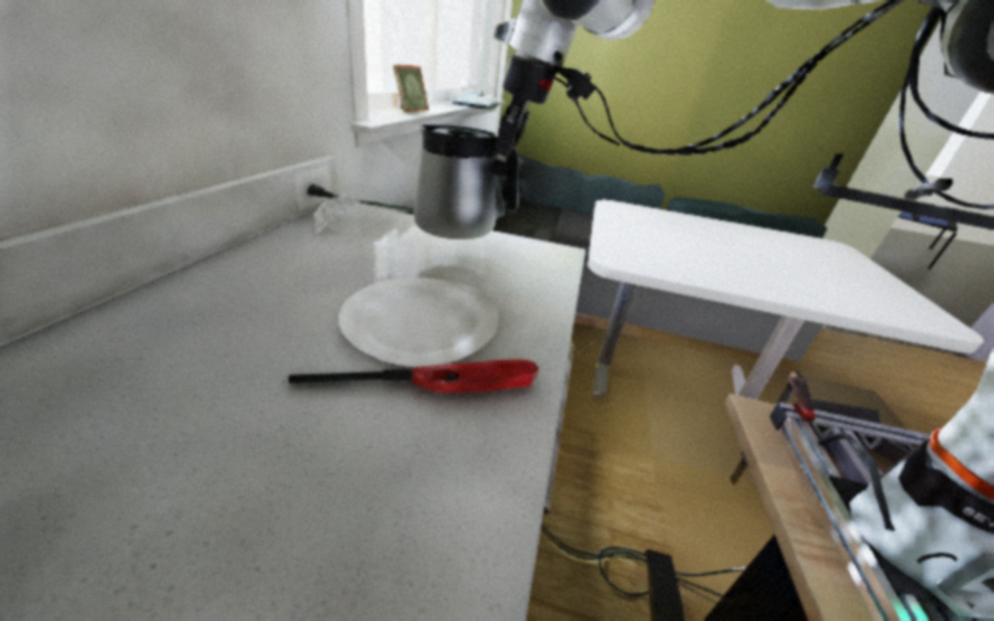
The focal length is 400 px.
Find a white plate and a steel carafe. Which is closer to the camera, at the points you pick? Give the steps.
White plate: pixel (466, 314), depth ≈ 62.1 cm
Steel carafe: pixel (466, 213), depth ≈ 69.3 cm
Comparison: 62.1 < 69.3
Answer: white plate
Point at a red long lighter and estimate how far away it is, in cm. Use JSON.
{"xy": [510, 370], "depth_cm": 47.5}
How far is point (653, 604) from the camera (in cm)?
103.7
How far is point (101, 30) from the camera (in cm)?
50.2
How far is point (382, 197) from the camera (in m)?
1.300
